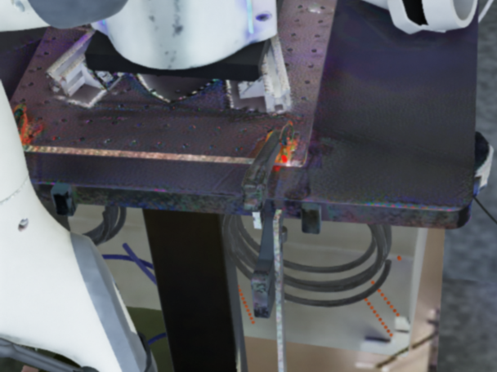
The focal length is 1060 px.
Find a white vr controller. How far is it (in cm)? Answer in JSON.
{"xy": [436, 15], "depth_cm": 106.6}
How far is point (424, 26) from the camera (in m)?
1.09
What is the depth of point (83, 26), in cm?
112.1
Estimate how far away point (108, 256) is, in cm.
126.0
